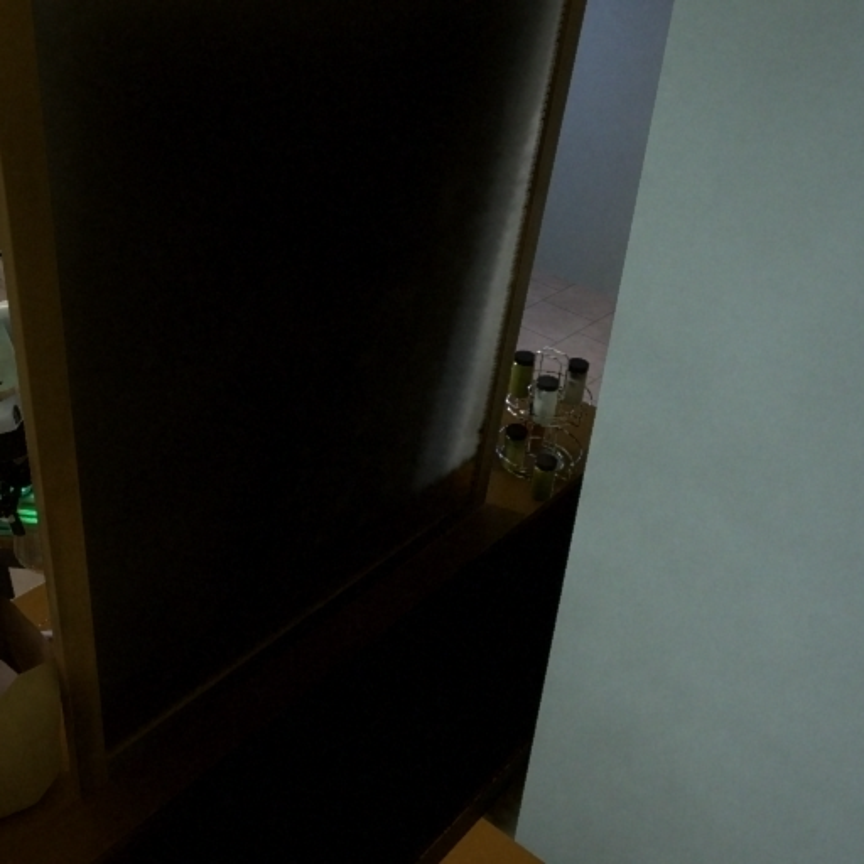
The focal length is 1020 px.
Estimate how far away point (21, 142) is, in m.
0.842
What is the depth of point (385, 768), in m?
1.908
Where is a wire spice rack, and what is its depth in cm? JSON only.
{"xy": [530, 456], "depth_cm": 209.6}
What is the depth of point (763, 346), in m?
1.461
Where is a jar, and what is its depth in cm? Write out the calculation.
Location: (547, 473)
Endpoints: (539, 501), (547, 453)
Size in pixels = √((547 - 539)² + (501 - 453)²) = 49 px
Physical size ≈ 9.4 cm
Depth = focal length × physical size / size in pixels = 1020 × 9.4 / 49 = 195.7 cm
